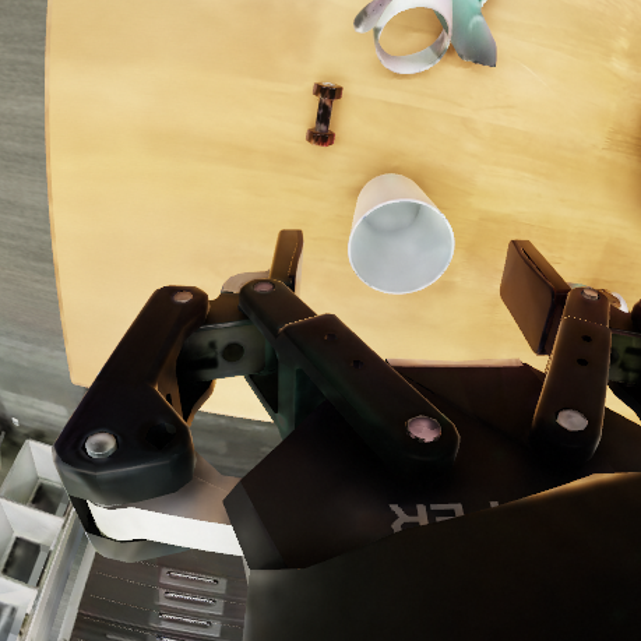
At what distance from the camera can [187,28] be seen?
1.113 feet

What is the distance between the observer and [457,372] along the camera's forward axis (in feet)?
0.328

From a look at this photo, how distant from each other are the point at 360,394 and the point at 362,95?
345 mm

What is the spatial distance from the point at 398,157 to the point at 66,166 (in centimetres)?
29.5

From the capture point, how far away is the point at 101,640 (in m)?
1.181

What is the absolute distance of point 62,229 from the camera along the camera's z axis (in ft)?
1.461

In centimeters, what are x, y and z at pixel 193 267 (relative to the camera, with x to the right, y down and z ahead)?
(-11.9, -4.8, 46.7)

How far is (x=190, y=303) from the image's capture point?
11.1cm

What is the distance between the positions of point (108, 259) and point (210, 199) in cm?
12.6

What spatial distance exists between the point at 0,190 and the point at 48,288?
1.072 ft

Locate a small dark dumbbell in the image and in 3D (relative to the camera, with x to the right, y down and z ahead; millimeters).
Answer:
[323, 126], at (2, -148, 372)

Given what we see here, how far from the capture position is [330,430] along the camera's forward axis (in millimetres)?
85

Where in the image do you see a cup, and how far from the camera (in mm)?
(395, 257), 411 mm

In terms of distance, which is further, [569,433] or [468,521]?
[569,433]

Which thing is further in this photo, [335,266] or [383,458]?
[335,266]

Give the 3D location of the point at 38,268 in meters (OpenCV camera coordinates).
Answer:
(-0.828, -0.128, 1.344)

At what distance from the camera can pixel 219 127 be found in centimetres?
38.8

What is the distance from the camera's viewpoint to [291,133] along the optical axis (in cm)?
39.1

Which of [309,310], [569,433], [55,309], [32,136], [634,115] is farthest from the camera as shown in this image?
[55,309]
